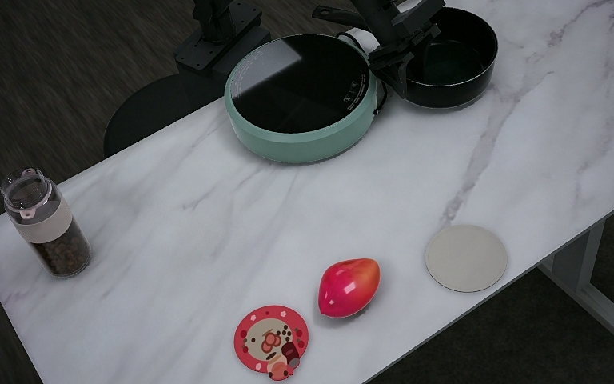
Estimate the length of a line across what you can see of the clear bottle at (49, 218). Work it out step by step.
True span ≈ 8.1 cm
Edges: (22, 236), (68, 206)
Span in the image = sqrt((68 - 22)^2 + (236 - 206)^2) = 55 px
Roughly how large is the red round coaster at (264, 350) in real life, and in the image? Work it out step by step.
True span ≈ 10.9 cm
Edges: (256, 371), (286, 307)
Span in the image = sqrt((286 - 256)^2 + (371 - 307)^2) = 71 px
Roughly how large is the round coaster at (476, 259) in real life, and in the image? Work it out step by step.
True span ≈ 12.3 cm
Edges: (425, 258), (507, 258)
Span in the image = 507 - 425 = 82 px
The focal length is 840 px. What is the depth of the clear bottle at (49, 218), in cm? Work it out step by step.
Depth = focal length * true span / span in the image = 840 * 8.1 / 55 = 123.7 cm
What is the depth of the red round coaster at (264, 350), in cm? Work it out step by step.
Depth = focal length * true span / span in the image = 840 * 10.9 / 71 = 129.0 cm
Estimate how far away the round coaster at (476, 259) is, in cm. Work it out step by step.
Depth = focal length * true span / span in the image = 840 * 12.3 / 82 = 126.0 cm
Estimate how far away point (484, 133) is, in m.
1.430
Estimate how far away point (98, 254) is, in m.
1.372
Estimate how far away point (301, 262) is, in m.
1.312
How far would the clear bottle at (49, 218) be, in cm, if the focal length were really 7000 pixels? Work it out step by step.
Depth = focal length * true span / span in the image = 7000 * 8.1 / 55 = 1030.9 cm
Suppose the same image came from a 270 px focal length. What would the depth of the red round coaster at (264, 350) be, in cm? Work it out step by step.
Depth = focal length * true span / span in the image = 270 * 10.9 / 71 = 41.5 cm
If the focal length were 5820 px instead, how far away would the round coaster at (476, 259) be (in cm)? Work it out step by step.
Depth = focal length * true span / span in the image = 5820 * 12.3 / 82 = 873.0 cm
